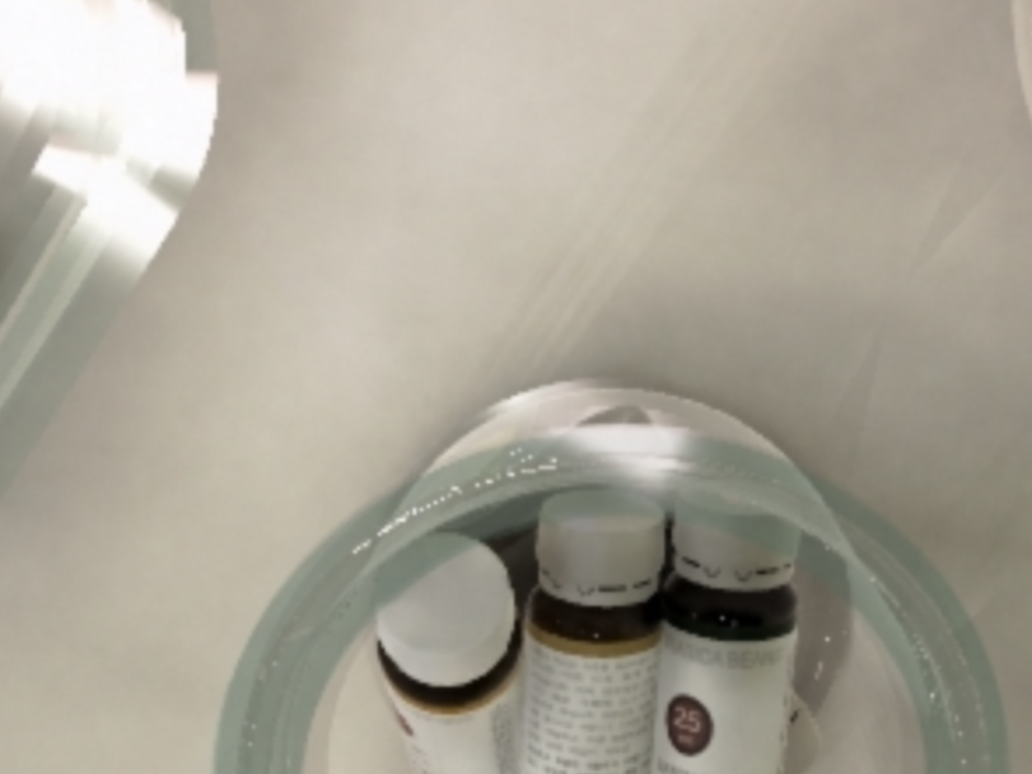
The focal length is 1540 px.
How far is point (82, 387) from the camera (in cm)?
28.6
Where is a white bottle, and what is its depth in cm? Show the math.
Pixel: (603, 660)
Edges: (518, 757), (650, 765)
Span in the image = √((650 − 518)² + (765 − 757)²) = 132 px
Actual span ≈ 2.3 cm
Depth = focal length × actual span / span in the image = 1540 × 2.3 / 132 = 26.8 cm
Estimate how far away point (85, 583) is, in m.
0.300
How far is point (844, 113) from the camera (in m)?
0.278
